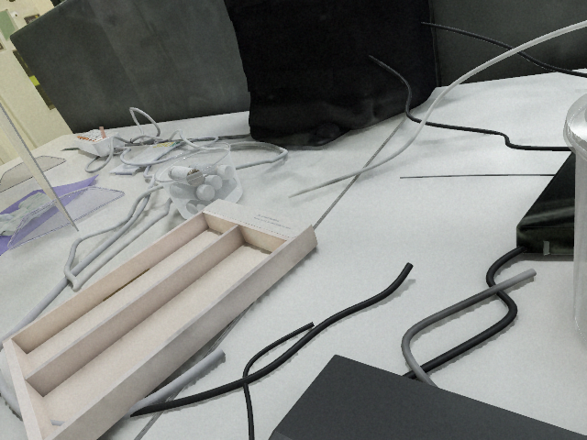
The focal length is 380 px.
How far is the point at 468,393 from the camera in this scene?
0.760ft

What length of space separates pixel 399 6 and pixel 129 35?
0.84 m

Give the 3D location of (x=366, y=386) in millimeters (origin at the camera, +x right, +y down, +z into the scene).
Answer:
(40, 92, 210)

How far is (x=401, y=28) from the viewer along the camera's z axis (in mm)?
574

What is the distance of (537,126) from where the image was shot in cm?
47.1

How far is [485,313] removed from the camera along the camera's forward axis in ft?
0.90

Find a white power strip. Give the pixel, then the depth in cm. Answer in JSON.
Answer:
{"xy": [93, 145], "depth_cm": 102.3}

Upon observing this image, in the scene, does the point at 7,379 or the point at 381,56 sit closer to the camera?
the point at 7,379

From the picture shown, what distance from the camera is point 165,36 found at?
39.76 inches

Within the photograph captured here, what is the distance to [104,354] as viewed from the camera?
1.170 ft

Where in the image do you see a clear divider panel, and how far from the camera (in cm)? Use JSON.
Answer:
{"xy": [49, 218], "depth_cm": 66.4}

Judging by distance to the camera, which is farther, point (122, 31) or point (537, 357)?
point (122, 31)

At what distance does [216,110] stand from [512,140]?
0.81 metres

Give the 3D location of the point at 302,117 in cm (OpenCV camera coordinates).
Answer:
(1.5, -17.7, 65.9)

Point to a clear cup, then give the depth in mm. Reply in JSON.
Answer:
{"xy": [227, 180], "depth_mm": 527}

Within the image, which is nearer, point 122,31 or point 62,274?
point 62,274

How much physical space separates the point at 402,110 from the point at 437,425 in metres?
0.54

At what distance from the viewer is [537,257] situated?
302 millimetres

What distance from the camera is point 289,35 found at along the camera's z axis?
627 mm

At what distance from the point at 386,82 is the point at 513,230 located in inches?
14.09

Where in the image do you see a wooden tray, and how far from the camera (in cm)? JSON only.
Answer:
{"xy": [154, 324], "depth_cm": 37.0}
